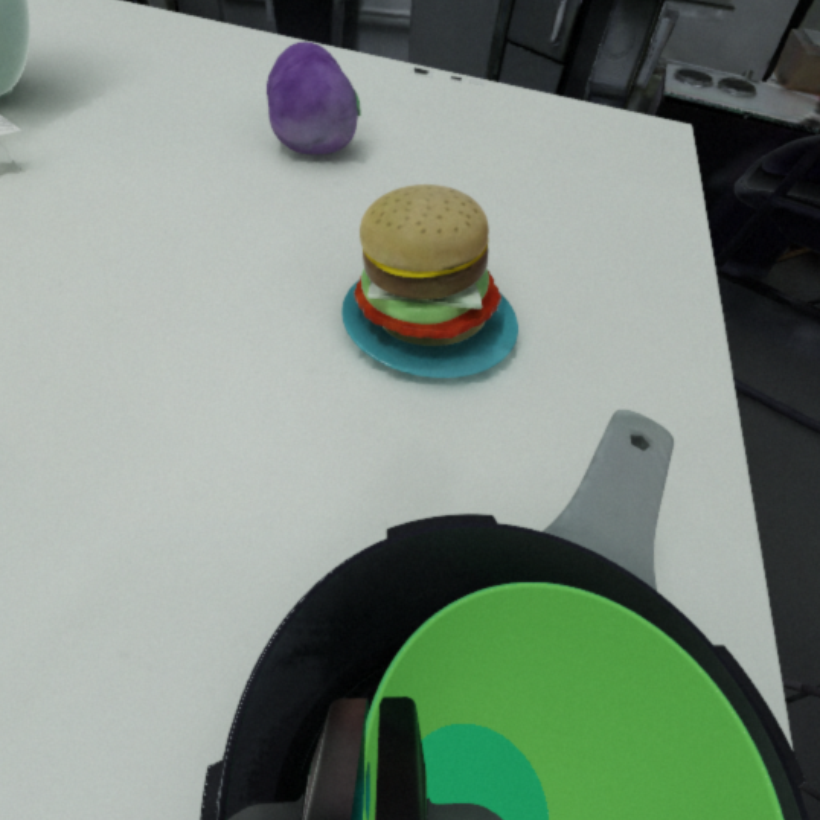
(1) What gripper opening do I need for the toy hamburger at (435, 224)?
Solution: Around 6.5 centimeters.
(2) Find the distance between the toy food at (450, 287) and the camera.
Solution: Around 26.0 centimeters.
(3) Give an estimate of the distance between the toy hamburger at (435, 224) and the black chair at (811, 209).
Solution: Around 136.9 centimeters.
